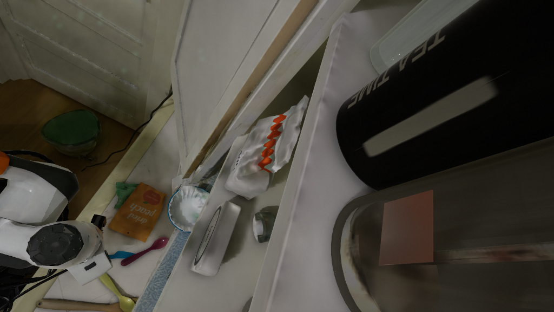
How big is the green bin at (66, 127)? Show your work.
Real size ~ 29.6 cm
Opposite edges: (65, 112), (78, 156)
Size in pixels = sqrt((78 - 65)**2 + (156 - 112)**2) = 46 px
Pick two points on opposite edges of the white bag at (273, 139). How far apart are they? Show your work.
Real size ~ 16.4 cm
Opposite edges: (241, 195), (292, 106)
Size in pixels = sqrt((292 - 241)**2 + (195 - 106)**2) = 103 px
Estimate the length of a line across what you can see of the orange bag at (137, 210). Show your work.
Real size ~ 13.0 cm
Opposite edges: (123, 203), (156, 220)
Size in pixels = sqrt((156 - 123)**2 + (220 - 203)**2) = 37 px
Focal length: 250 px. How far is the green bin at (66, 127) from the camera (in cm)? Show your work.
Depth = focal length * real size / size in pixels = 250 * 29.6 / 46 = 160.9 cm
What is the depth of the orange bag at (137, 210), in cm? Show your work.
Depth = focal length * real size / size in pixels = 250 * 13.0 / 37 = 87.8 cm
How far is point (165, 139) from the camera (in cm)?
107.1
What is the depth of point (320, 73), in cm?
21.3
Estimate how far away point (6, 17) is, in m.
1.26
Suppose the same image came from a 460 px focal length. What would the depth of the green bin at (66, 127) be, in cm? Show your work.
Depth = focal length * real size / size in pixels = 460 * 29.6 / 46 = 296.0 cm
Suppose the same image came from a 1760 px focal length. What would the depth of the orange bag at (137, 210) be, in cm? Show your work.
Depth = focal length * real size / size in pixels = 1760 * 13.0 / 37 = 618.4 cm
